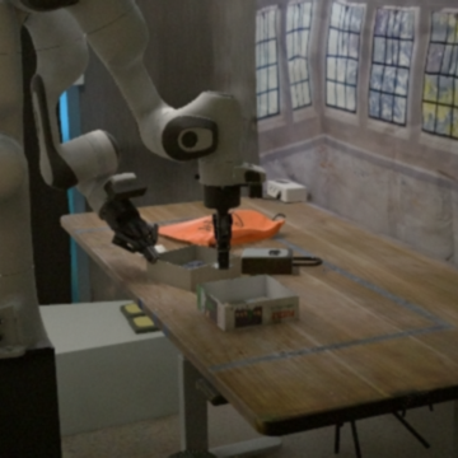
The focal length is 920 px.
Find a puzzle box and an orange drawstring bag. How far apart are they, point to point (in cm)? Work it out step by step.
Puzzle box: pixel (269, 291), depth ≈ 190.8 cm
Orange drawstring bag: pixel (248, 222), depth ≈ 242.8 cm
Difference in the image plane ≈ 15.0 cm
Depth difference = 242.8 − 190.8 = 52.0 cm
Total distance = √(difference in the image plane² + depth difference²) = √(15.0² + 52.0²) = 54.1 cm
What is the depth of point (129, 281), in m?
2.06
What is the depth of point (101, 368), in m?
3.23
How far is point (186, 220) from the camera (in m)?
2.61
